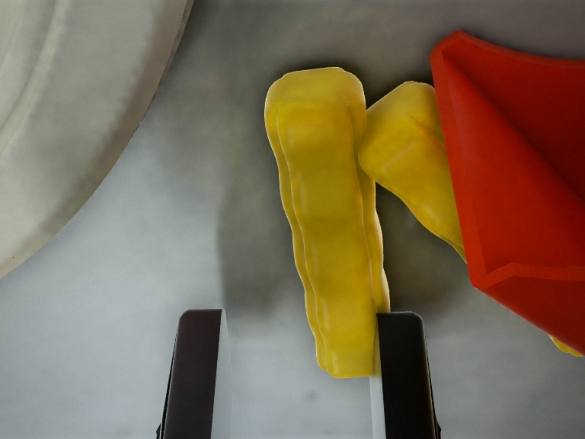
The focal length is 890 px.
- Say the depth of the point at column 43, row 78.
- 95 mm.
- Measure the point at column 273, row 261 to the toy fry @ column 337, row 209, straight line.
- 27 mm.
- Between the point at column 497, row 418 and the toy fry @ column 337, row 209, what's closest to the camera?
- The toy fry @ column 337, row 209.
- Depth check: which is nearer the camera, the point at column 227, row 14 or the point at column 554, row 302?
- The point at column 554, row 302.
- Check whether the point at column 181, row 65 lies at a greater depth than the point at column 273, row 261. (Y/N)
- N.
